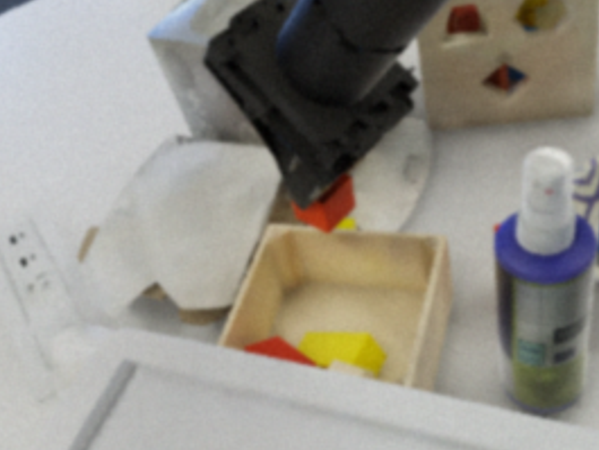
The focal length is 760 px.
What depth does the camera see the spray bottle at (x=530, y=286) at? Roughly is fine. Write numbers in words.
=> fifteen inches
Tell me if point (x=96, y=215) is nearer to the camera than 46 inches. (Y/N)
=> Y
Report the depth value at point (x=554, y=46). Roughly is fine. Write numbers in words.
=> twenty-four inches
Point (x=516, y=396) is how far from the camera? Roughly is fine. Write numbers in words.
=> nineteen inches
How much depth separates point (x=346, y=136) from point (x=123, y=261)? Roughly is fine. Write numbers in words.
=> seven inches
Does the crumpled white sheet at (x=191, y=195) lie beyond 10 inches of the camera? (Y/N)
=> Y
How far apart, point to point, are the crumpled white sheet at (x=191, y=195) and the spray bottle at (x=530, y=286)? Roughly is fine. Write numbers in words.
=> eleven inches
